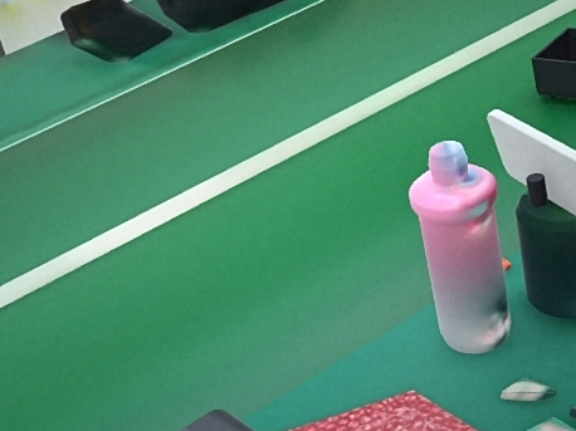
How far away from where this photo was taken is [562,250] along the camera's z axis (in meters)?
1.042

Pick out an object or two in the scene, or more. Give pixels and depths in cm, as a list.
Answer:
- white phone (542, 171): 103.8 cm

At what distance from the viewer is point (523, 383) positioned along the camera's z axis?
39.67 inches

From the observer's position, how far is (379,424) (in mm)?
1005

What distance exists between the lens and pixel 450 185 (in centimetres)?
99.3

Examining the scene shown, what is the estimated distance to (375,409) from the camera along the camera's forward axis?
102.4 cm

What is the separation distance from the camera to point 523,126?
1031 millimetres

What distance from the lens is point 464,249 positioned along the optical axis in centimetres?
100.5
